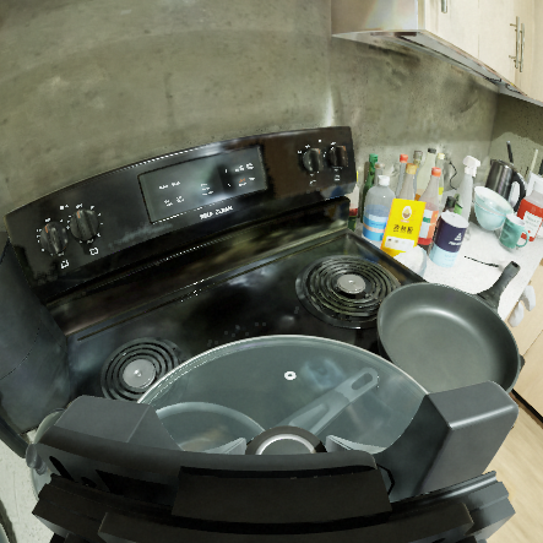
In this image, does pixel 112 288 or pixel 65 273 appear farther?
pixel 112 288

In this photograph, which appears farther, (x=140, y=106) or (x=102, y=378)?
(x=140, y=106)

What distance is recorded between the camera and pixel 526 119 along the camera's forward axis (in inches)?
39.15

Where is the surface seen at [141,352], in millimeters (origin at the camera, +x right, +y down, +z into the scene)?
(-229, 141, 454)

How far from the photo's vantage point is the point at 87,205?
1.332 ft

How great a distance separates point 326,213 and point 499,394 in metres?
0.688

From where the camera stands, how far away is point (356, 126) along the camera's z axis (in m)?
0.744

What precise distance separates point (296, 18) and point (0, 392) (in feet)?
3.127

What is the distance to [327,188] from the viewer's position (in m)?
0.640

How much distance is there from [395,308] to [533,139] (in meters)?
1.584

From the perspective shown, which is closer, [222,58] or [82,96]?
[82,96]

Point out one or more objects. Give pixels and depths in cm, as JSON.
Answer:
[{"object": "air fryer", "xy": [16, 400], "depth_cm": 31.3}]

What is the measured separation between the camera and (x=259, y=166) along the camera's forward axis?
54.5 centimetres

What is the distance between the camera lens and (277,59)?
53.1cm

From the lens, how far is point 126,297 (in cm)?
52.4

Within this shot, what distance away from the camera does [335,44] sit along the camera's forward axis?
565mm

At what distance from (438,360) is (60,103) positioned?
813 millimetres

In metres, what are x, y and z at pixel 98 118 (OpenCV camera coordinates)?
(-0.327, -0.295, 0.422)
